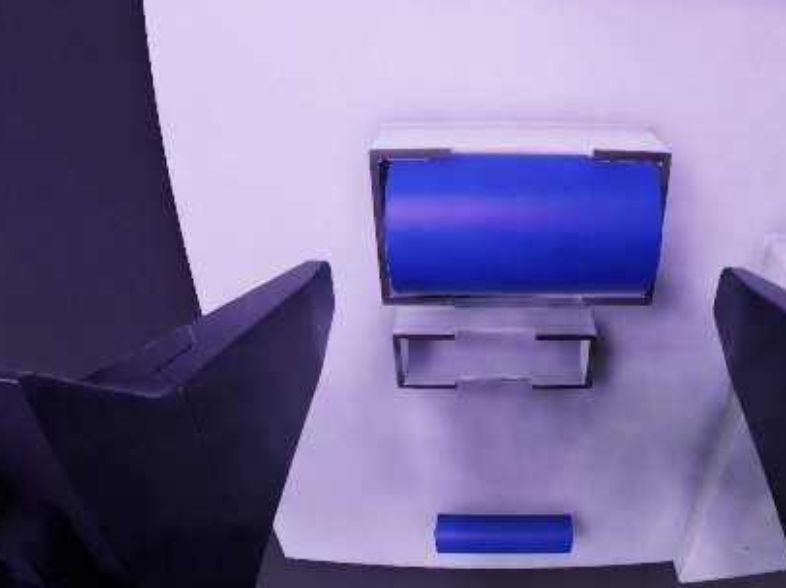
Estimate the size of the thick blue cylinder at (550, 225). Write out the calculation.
Actual size ≈ 5.7 cm
Edges: (383, 225), (662, 225)
Size in the image = 662 - 383 = 279 px
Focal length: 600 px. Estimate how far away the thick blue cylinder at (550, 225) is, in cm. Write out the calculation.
Distance = focal length * actual size / size in the image = 600 * 5.7 / 279 = 12.3 cm
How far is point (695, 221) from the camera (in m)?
0.154
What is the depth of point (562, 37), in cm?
13.1
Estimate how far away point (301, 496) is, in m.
0.212
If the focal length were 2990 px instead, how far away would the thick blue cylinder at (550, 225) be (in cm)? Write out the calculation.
Distance = focal length * actual size / size in the image = 2990 * 5.7 / 279 = 61.1 cm
